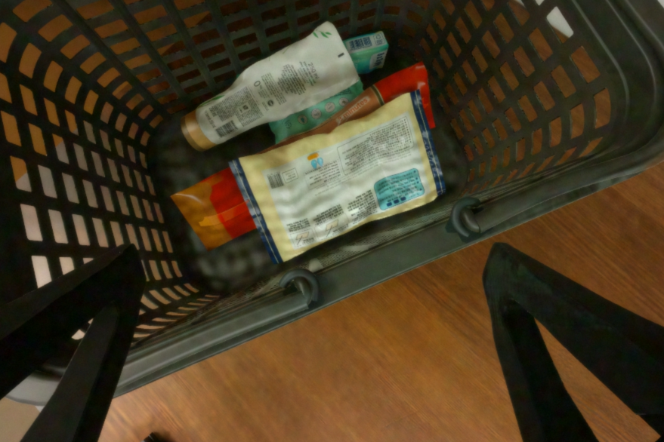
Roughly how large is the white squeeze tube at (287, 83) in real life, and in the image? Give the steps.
Real span ≈ 20.6 cm
Edge pixels: (188, 141), (346, 49)
Span in pixels = sqrt((346 - 188)^2 + (141 - 49)^2) = 183 px
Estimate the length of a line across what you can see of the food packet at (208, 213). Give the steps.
Real span ≈ 6.2 cm
Edge pixels: (189, 223), (243, 197)
Span in pixels = sqrt((243 - 189)^2 + (223 - 197)^2) = 60 px
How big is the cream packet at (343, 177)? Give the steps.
Real span ≈ 21.5 cm
Edge pixels: (250, 213), (434, 143)
Span in pixels = sqrt((434 - 250)^2 + (213 - 143)^2) = 197 px
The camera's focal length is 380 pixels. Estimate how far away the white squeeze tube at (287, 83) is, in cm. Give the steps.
Distance = focal length * real span / span in pixels = 380 * 20.6 / 183 = 42.8 cm
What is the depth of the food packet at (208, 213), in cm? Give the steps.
Distance = focal length * real span / span in pixels = 380 * 6.2 / 60 = 39.3 cm
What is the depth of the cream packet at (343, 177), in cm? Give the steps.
Distance = focal length * real span / span in pixels = 380 * 21.5 / 197 = 41.5 cm
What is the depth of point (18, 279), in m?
0.216
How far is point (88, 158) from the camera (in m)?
0.333
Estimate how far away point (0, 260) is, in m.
0.211
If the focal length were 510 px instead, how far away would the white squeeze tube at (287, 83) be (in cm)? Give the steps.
Distance = focal length * real span / span in pixels = 510 * 20.6 / 183 = 57.4 cm
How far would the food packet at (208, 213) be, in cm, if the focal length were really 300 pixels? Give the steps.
Distance = focal length * real span / span in pixels = 300 * 6.2 / 60 = 31.0 cm
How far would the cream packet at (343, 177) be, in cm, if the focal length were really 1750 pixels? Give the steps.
Distance = focal length * real span / span in pixels = 1750 * 21.5 / 197 = 191.0 cm
